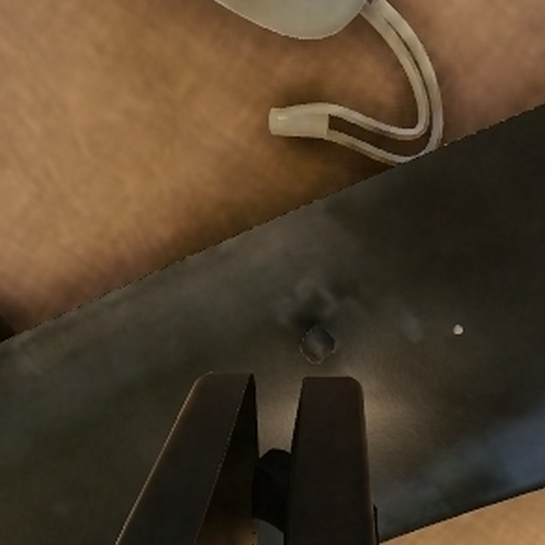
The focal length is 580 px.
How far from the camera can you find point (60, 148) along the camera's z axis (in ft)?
0.61

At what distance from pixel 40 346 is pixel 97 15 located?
0.315 ft

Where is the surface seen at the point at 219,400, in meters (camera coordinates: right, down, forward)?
(-0.005, 0.013, 0.060)

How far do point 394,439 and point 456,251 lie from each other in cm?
5.9

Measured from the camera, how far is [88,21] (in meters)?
0.18

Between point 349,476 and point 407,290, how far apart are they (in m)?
0.12

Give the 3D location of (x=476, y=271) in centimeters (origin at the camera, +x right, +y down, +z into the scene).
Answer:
(5.7, 0.0, 15.6)

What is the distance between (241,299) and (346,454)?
11.7 cm

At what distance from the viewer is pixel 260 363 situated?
0.17 meters

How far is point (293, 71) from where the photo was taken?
174 millimetres

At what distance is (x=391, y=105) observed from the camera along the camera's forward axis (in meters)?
0.17

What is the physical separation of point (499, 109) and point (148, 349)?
4.88 inches

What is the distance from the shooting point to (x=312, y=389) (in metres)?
0.06

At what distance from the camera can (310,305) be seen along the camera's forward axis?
0.544 feet

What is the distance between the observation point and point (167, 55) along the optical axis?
178mm

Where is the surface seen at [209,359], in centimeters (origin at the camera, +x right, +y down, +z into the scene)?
(-1.8, 2.6, 17.3)

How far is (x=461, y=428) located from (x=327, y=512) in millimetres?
134

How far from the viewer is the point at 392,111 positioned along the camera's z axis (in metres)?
0.17
